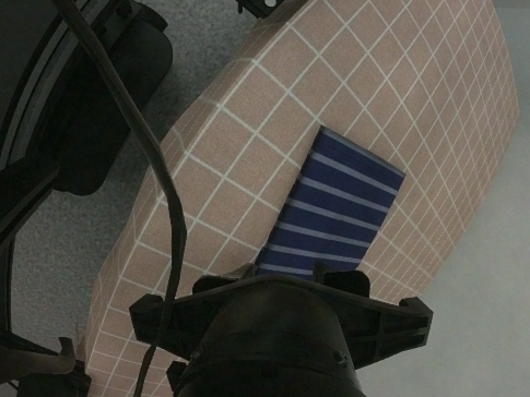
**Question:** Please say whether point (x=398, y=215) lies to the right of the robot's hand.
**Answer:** yes

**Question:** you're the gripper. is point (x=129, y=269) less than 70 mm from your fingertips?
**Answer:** no

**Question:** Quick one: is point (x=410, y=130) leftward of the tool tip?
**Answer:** no

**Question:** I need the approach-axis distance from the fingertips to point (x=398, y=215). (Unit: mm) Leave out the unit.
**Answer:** 167

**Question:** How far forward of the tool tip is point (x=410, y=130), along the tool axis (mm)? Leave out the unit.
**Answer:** 119

